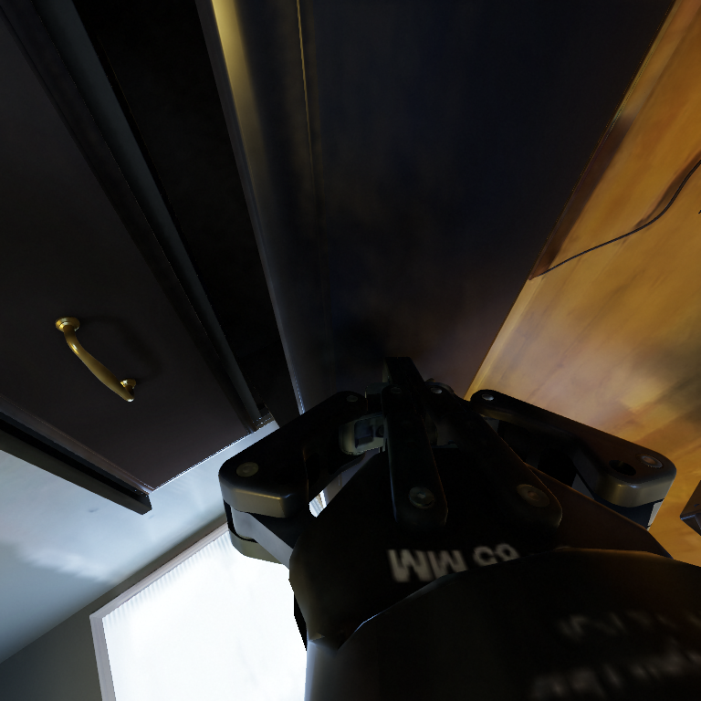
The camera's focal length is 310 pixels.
To be aimed dead at the surface at x=145, y=267, I should move in my camera view up.
For the fingertips to be even with the surface at x=1, y=198, the arm must advance 8.8 centimeters.
In the tool frame, the up-or-down offset from the tool line to the surface at x=27, y=26 is 17.8 centimeters up.
Along where the gripper points, the separation between its tips and the surface at x=27, y=26 is 8.3 centimeters.
Lining the jaws up with the surface at x=1, y=198 requires a translation of 25.4 centimeters to the left and 9.1 centimeters up.
Taken left-right from the claw, the surface at x=145, y=267 is located 20.7 centimeters to the left.
The horizontal offset in the image from the tool tip to the surface at x=27, y=26 is 20.2 centimeters to the left.
The forward distance from the fingertips along the gripper's axis to the surface at x=145, y=267 is 15.0 centimeters.
